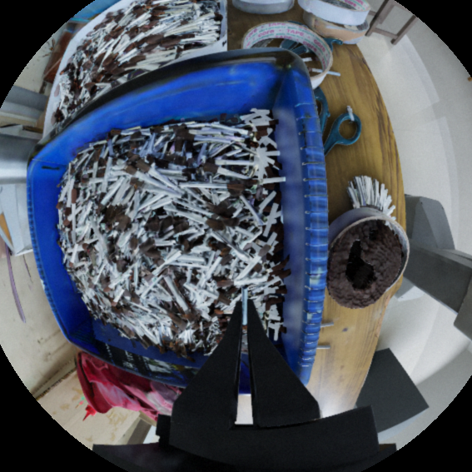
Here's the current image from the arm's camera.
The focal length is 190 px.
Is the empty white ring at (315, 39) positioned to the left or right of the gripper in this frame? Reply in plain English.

Right, that's it.

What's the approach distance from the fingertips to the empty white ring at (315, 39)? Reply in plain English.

It's 4.6 in.

